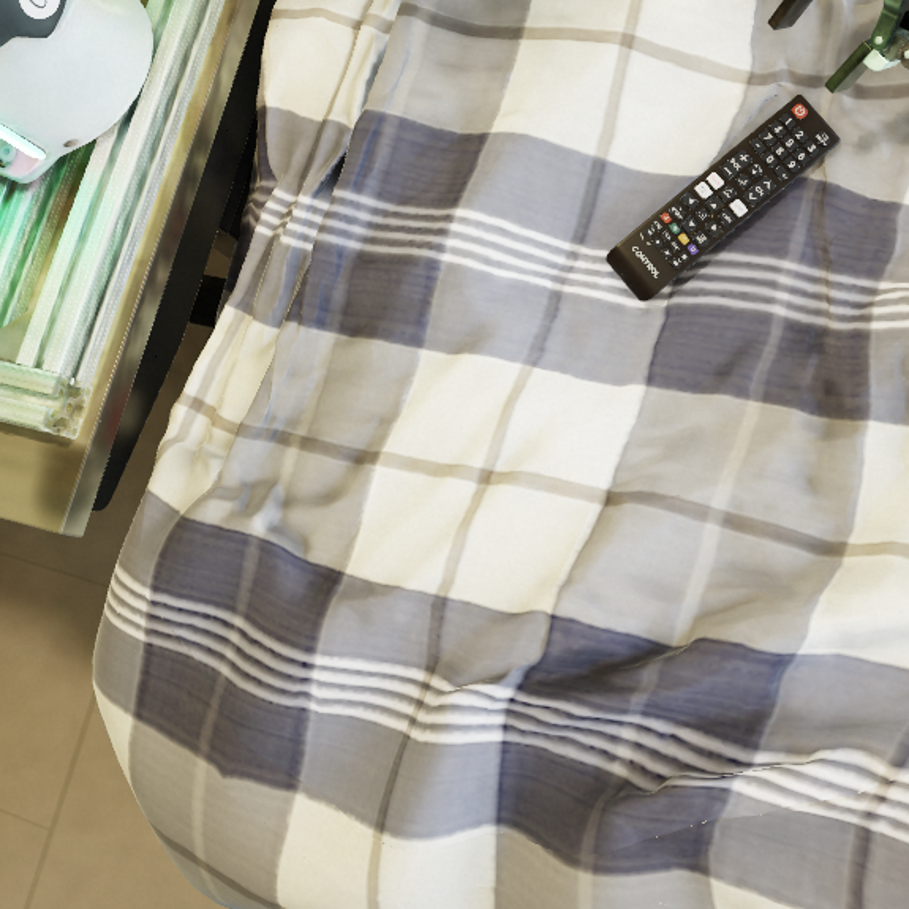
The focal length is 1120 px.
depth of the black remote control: 73.5 cm.
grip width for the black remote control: 4.1 cm.
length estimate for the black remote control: 17.0 cm.
